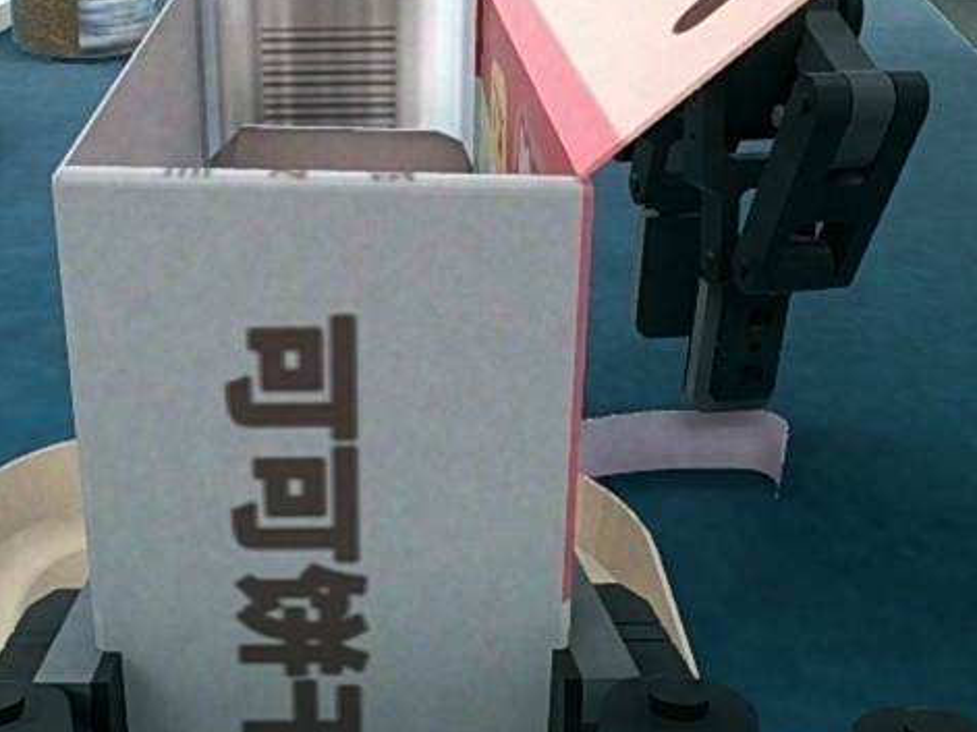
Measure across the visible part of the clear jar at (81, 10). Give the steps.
Physical size ≈ 8.1 cm
Edge pixels: (10, 12), (157, 9)
Size in the image = √((157 − 10)² + (12 − 9)²) = 147 px
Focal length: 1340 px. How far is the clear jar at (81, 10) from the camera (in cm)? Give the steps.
Depth = focal length × physical size ÷ size in the image = 1340 × 8.1 ÷ 147 = 73.8 cm
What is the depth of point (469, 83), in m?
0.204
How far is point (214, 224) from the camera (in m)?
0.106
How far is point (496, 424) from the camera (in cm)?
11.2
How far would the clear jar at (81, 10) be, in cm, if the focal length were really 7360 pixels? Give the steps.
Depth = focal length × physical size ÷ size in the image = 7360 × 8.1 ÷ 147 = 405.6 cm
